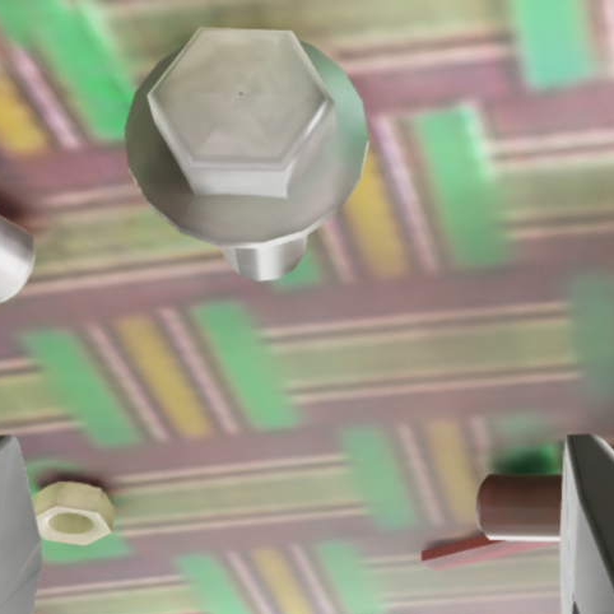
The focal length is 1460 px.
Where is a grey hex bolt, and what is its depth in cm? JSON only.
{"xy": [260, 99], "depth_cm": 14.3}
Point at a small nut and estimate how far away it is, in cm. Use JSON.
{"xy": [92, 517], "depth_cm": 23.1}
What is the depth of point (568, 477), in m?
0.119
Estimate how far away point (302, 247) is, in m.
0.173
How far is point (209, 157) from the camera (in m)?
0.141
